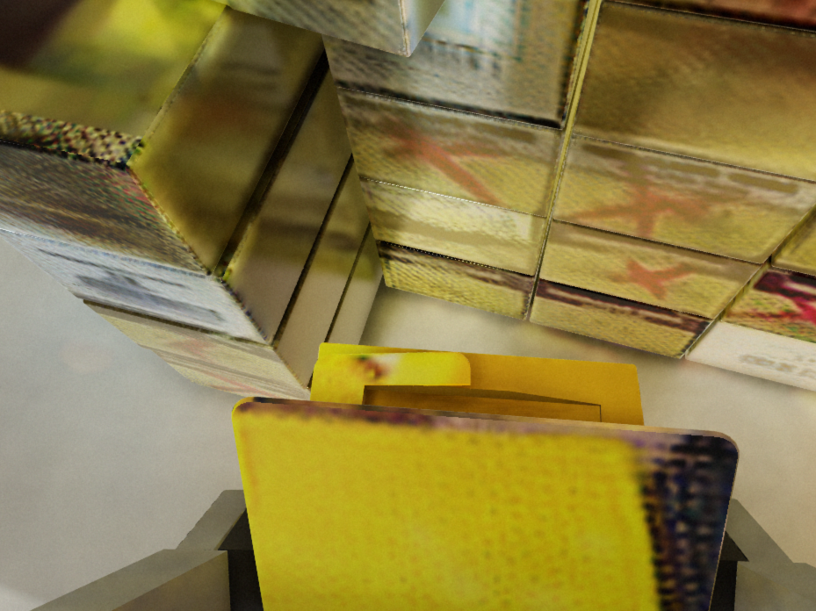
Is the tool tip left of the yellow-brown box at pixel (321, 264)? No.
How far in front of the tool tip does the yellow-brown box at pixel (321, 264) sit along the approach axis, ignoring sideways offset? 59 mm.
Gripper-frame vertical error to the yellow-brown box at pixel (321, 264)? Up: 33 mm.
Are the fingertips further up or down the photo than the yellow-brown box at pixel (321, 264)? Down.
